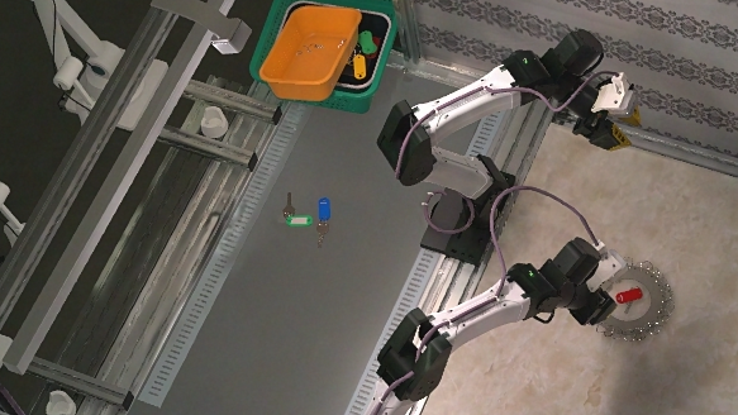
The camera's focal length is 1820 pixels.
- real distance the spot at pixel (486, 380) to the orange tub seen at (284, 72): 0.7 meters
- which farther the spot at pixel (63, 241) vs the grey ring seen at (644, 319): The spot at pixel (63, 241)
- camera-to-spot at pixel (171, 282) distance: 3.5 meters
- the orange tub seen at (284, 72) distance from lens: 3.5 meters
